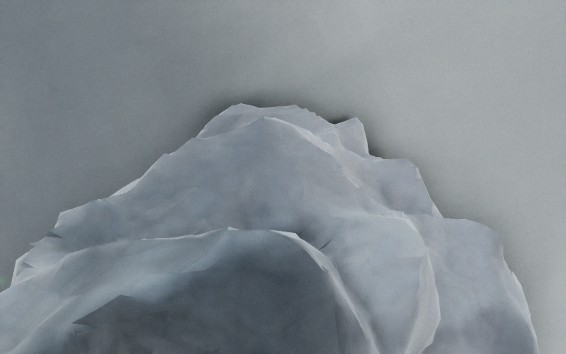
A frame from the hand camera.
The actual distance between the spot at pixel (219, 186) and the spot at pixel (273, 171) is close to 0.8 cm.
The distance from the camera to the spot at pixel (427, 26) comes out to 15.3 cm.
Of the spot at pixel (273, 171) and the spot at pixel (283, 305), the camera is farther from the spot at pixel (273, 171).
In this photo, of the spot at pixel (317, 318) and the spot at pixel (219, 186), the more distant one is the spot at pixel (219, 186).
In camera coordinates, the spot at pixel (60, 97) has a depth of 14.8 cm.
